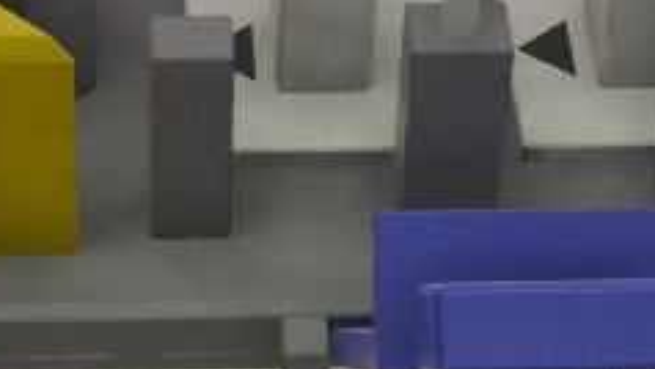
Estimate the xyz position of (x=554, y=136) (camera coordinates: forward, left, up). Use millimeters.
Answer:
(312, -24, 5)

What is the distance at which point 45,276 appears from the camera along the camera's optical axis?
0.974 feet

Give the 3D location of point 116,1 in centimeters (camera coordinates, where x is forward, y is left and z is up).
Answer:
(33.1, 2.3, 2.0)

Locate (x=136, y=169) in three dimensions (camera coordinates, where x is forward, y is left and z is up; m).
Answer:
(0.310, 0.020, 0.002)

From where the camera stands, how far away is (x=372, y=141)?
31.1 cm

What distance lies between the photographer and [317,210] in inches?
12.04

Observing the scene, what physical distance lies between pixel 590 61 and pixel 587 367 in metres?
0.096

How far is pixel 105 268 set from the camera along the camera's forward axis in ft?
0.978

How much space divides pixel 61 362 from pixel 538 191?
5.4 centimetres

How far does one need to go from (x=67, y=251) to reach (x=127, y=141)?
18mm

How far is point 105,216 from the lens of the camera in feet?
0.997

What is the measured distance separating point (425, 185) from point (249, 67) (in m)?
0.029

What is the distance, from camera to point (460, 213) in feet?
0.807

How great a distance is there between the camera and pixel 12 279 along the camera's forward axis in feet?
0.972

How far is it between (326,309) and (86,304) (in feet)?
0.075

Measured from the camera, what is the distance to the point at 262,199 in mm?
307

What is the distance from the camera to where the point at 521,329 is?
23.0 cm
